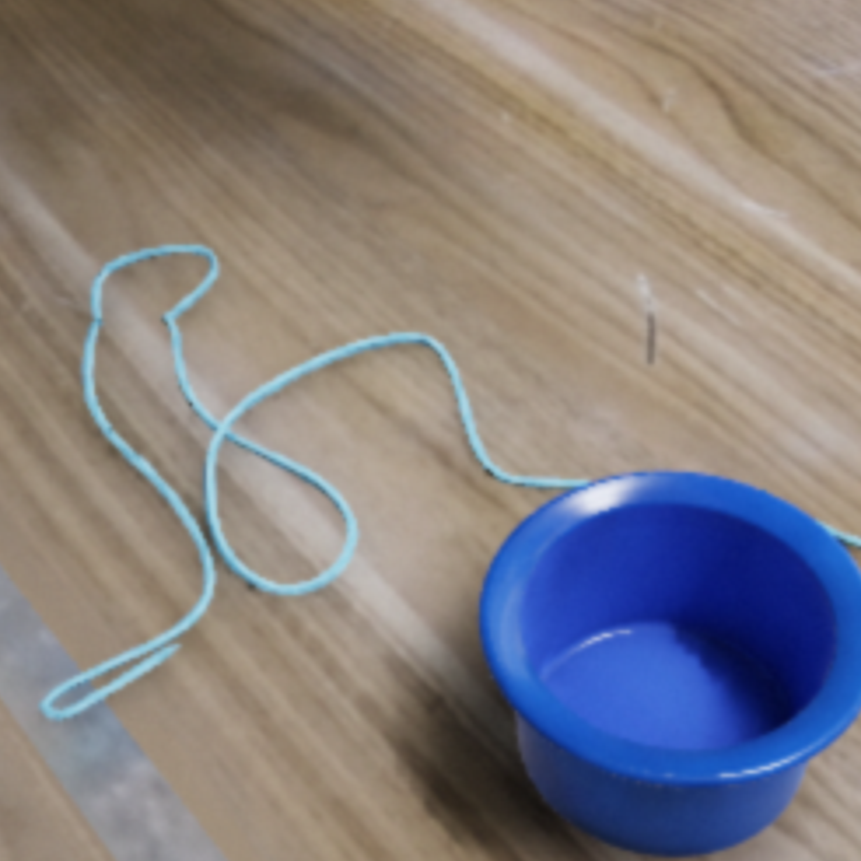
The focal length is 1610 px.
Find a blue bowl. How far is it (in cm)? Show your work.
Position in the image: (705, 607)
Opposite edges: (546, 800), (780, 500)
Size in pixels = √((780 − 546)² + (800 − 500)²) = 380 px
Real size ≈ 8.3 cm
Distance from the camera = focal length × real size ÷ size in pixels = 1610 × 8.3 ÷ 380 = 35.2 cm
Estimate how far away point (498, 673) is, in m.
0.33
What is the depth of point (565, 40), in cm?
55.7
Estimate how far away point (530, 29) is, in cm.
56.3
